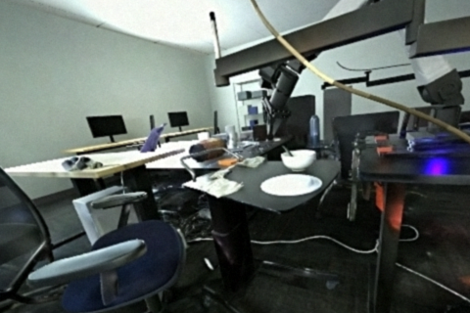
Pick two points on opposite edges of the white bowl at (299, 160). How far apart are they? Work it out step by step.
Actual size ≈ 11.4 cm
Edge pixels: (282, 160), (314, 160)
Apparent size = 314 - 282 = 32 px
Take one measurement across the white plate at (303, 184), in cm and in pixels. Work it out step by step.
Actual size ≈ 19.1 cm
Edge pixels: (261, 184), (321, 184)
Apparent size = 321 - 261 = 60 px
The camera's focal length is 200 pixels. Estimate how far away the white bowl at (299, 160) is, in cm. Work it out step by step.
Depth = focal length · actual size / apparent size = 200 · 11.4 / 32 = 71.2 cm
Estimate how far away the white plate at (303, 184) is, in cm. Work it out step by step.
Depth = focal length · actual size / apparent size = 200 · 19.1 / 60 = 63.7 cm
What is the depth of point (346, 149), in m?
2.168
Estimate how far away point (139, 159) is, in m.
1.202
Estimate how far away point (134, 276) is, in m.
0.615
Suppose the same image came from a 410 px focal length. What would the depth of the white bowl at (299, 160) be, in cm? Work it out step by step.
Depth = focal length · actual size / apparent size = 410 · 11.4 / 32 = 146.1 cm
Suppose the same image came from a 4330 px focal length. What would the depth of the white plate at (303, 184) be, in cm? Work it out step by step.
Depth = focal length · actual size / apparent size = 4330 · 19.1 / 60 = 1378.4 cm
